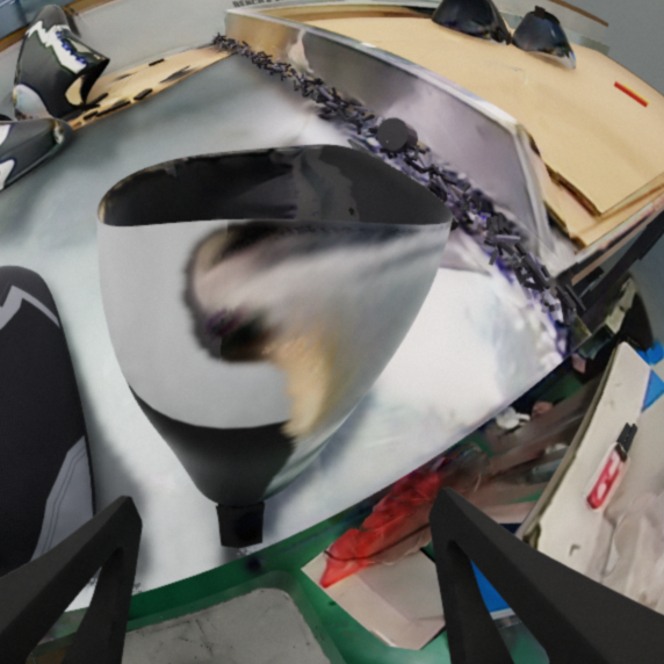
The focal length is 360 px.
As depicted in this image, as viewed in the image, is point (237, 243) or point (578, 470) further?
point (578, 470)

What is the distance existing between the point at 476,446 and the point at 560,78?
70.5 centimetres

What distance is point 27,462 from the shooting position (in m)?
0.099

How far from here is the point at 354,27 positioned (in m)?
0.467

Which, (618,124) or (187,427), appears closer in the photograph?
(187,427)

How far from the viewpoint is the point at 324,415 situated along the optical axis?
0.081 m

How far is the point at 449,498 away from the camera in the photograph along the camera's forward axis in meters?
0.085

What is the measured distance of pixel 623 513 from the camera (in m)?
0.247

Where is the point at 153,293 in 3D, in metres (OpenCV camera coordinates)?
(-0.034, -0.008, 0.062)

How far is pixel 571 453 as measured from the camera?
285mm

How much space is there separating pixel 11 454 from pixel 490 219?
0.952 feet

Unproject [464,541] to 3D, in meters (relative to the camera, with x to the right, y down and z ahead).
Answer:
(0.034, 0.050, 0.073)

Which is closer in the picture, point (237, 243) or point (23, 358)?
point (237, 243)

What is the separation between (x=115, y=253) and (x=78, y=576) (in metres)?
0.073

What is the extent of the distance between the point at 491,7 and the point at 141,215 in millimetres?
779

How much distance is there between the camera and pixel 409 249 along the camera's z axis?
0.079 m

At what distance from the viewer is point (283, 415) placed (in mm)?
72

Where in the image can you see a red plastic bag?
[388, 525]
